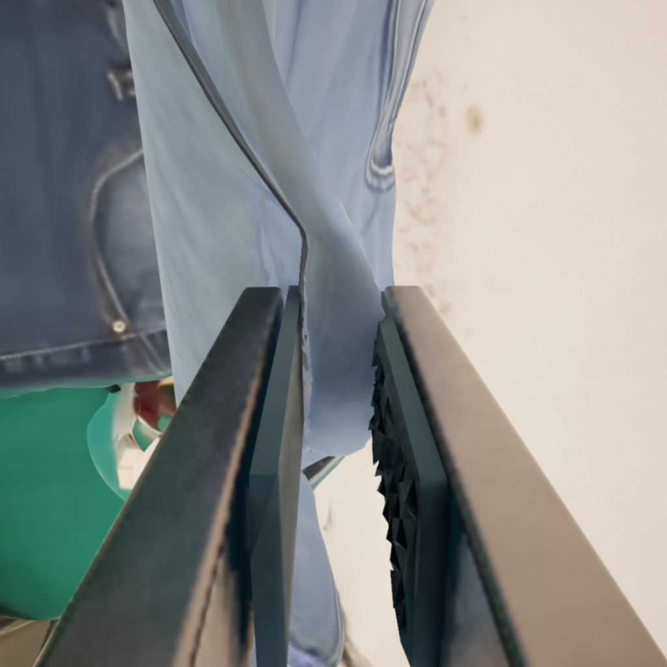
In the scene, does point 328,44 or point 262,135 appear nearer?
point 262,135

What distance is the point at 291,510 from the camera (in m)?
0.060

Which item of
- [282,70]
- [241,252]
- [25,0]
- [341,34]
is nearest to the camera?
[241,252]

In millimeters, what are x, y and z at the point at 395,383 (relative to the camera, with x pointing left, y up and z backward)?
(-6, -5, -60)

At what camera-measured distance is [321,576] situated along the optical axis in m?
0.181

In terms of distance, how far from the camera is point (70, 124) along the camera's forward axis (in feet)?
1.061

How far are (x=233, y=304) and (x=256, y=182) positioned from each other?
2.6 cm

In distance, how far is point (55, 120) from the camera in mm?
320

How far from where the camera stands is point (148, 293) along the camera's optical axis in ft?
1.229

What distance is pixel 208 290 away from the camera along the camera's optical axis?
0.123 meters

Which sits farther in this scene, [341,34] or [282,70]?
[341,34]

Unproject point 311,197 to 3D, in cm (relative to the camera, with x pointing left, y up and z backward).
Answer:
(0.3, 1.9, -8.5)

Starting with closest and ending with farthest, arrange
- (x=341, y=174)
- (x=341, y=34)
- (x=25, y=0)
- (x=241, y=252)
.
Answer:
(x=241, y=252), (x=341, y=34), (x=341, y=174), (x=25, y=0)

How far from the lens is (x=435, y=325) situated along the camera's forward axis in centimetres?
7.6

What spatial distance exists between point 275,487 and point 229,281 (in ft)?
0.251

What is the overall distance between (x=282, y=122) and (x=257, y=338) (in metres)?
0.033

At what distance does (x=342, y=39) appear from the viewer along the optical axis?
18.8 cm

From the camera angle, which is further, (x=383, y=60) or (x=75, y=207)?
(x=75, y=207)

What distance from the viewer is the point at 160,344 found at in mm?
383

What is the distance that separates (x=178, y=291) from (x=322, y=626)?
103 millimetres

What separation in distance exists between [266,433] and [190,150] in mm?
80

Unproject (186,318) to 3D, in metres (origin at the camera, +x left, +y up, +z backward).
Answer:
(0.033, 0.003, -0.137)

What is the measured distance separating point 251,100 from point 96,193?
29.1 cm
